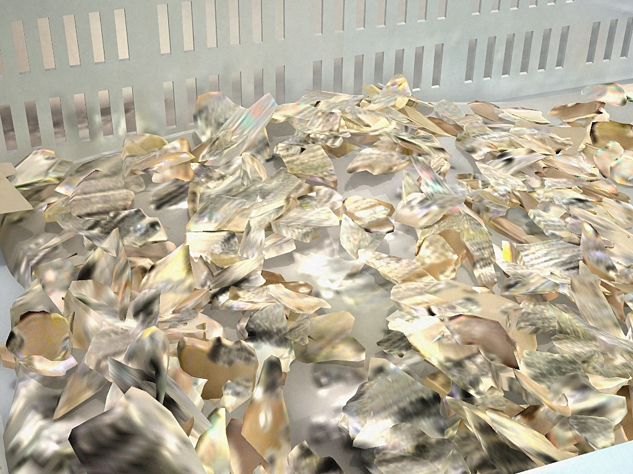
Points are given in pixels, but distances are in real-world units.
> Determine the distance from pixel 419,432 to pixel 512,73. Tell me briefly.
Close to 296 mm.
> How long would a straight line from pixel 307,323 to pixel 477,32 be? Tell me briefly.
248 mm
> Looking at this photo, is pixel 512,73 farther from the camera than pixel 419,432? Answer yes or no.
Yes.
> So how far away from us is pixel 477,32 in this picture? Answer in a sentence.
It's roughly 555 mm from the lens.
> By how much does the camera's distance to pixel 326,66 exceed its distance to pixel 199,311? Tell me briefly.
Roughly 143 mm.
